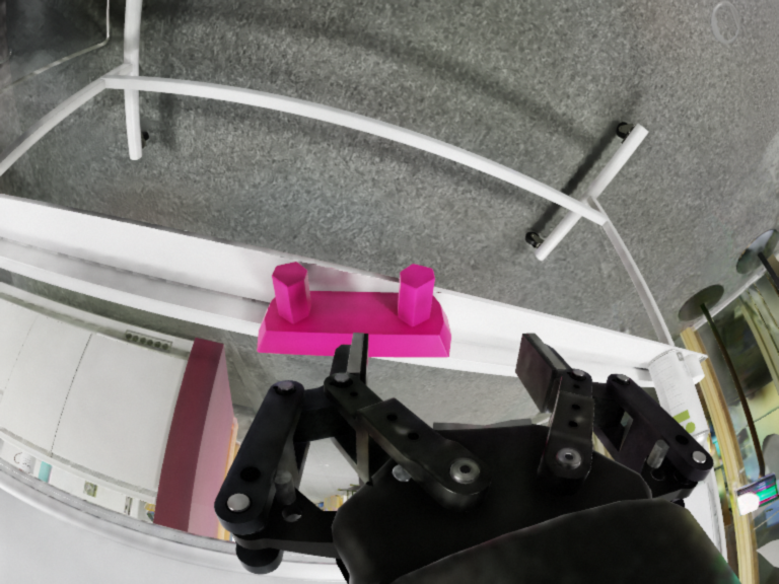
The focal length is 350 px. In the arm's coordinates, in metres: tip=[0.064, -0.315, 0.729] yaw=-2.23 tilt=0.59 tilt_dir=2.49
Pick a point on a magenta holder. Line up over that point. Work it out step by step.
Magenta holder: at (398, 313)
Where the gripper would land: (399, 41)
Gap right in the picture ≈ -0.018 m
Gap up in the picture ≈ -0.068 m
Picture right, in the arm's axes = (cos(yaw), sin(yaw)) = (cos(-2.23), sin(-2.23)) = (-0.612, -0.790)
Picture up, in the arm's axes = (-sin(yaw), cos(yaw)) = (0.790, -0.612)
Move = gap right * picture right + gap up * picture up = -0.018 * (-0.612, -0.790) + (-0.068) * (0.790, -0.612) = (-0.043, 0.056) m
Target = tip + move = (0.064, -0.315) + (-0.043, 0.056) = (0.021, -0.259) m
Length of the move = sqrt((-0.043)^2 + 0.056^2) = 0.071 m
Lined up to begin with (within 0.02 m)? 0.071 >= 0.02, so no
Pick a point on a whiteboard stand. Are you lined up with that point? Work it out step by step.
Whiteboard stand: at (497, 330)
Where the gripper would land: (399, 41)
Gap right in the picture ≈ 0.088 m
Gap up in the picture ≈ -0.138 m
Picture right, in the arm's axes = (cos(yaw), sin(yaw)) = (cos(-2.23), sin(-2.23)) = (-0.612, -0.790)
Picture up, in the arm's axes = (-sin(yaw), cos(yaw)) = (0.790, -0.612)
Move = gap right * picture right + gap up * picture up = 0.088 * (-0.612, -0.790) + (-0.138) * (0.790, -0.612) = (-0.163, 0.015) m
Target = tip + move = (0.064, -0.315) + (-0.163, 0.015) = (-0.099, -0.300) m
Length of the move = sqrt((-0.163)^2 + 0.015^2) = 0.164 m
Lined up (within 0.02 m)? 0.164 >= 0.02, so no
